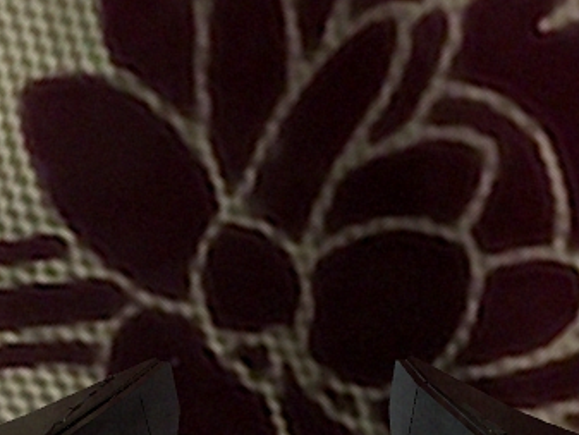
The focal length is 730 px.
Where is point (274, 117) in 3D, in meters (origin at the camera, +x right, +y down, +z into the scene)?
(-0.003, -0.016, 0.122)

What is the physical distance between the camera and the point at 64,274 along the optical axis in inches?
4.75

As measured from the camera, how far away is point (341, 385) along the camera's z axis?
0.124 m

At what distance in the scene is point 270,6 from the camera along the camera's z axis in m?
0.119

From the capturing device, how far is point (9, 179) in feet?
0.392

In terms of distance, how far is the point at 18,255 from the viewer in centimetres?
12.0

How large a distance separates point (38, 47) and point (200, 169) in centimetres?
3.2

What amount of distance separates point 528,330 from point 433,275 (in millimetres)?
19

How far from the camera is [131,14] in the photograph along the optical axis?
11.8 centimetres

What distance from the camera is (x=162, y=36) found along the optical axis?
118mm

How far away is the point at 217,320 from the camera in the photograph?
0.123 meters

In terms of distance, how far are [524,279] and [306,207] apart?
39 millimetres

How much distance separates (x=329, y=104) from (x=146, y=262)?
40mm

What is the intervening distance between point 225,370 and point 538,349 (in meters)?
0.053

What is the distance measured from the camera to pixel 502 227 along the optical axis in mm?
123

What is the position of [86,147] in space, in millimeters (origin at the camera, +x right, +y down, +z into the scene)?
(-32, -11, 119)

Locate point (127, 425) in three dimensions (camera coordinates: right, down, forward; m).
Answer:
(-0.017, 0.022, 0.077)
